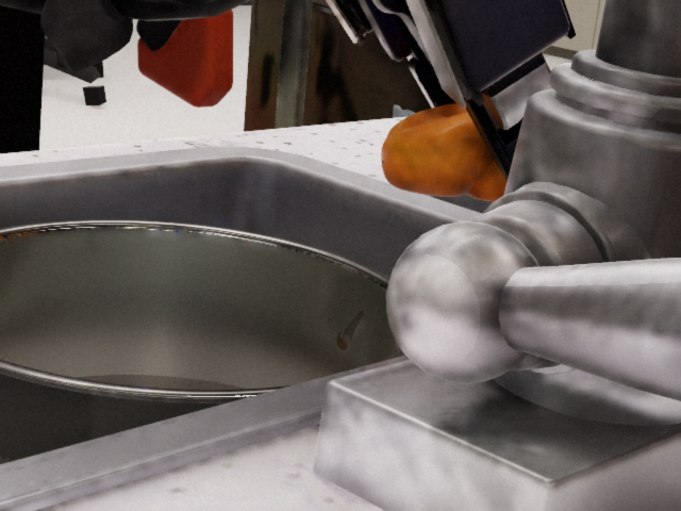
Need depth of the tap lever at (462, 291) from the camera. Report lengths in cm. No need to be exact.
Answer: 21
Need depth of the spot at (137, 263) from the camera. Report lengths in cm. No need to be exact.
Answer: 41
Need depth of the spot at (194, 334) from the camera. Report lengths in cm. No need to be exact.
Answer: 42
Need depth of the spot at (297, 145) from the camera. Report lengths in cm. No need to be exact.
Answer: 52
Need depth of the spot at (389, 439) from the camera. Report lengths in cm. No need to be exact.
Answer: 24
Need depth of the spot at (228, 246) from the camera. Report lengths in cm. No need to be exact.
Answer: 41
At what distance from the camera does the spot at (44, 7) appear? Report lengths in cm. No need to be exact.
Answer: 30
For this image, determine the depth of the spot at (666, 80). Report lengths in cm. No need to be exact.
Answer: 24
